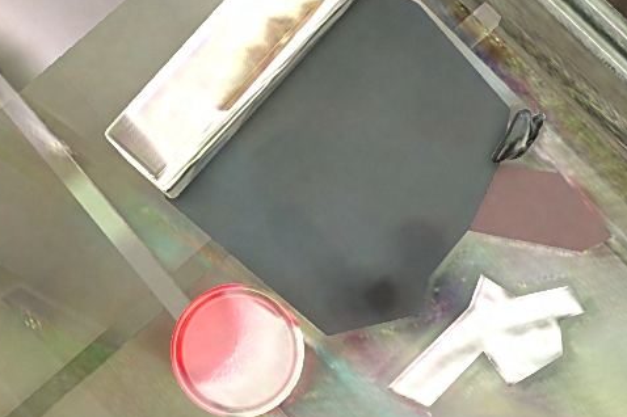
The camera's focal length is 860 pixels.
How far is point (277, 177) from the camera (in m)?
1.23
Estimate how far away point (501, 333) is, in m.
1.15
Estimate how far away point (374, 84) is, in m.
1.23
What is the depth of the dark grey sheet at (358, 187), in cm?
121.1
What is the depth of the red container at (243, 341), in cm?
99.5
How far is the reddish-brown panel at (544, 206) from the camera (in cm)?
119.0
